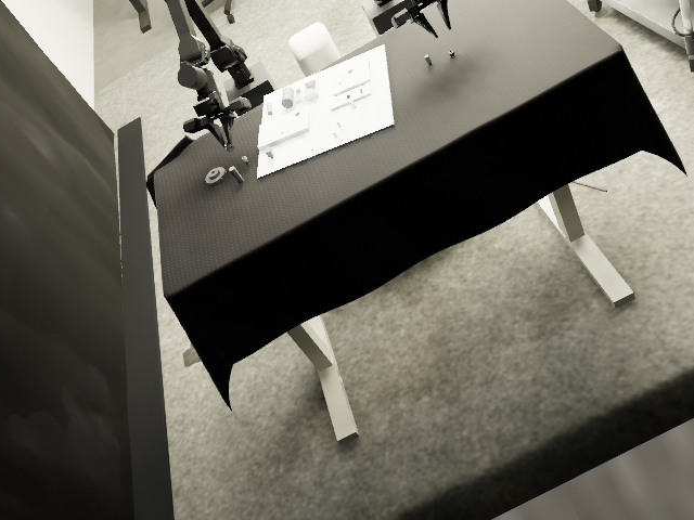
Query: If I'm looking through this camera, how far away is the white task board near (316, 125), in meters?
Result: 2.00
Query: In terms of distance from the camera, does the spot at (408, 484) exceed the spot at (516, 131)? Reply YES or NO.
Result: YES
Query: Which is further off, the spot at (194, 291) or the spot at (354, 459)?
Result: spot at (354, 459)
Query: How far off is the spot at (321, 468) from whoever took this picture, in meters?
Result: 2.27
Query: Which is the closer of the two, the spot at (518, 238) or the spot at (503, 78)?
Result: spot at (503, 78)
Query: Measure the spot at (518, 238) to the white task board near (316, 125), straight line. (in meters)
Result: 0.88
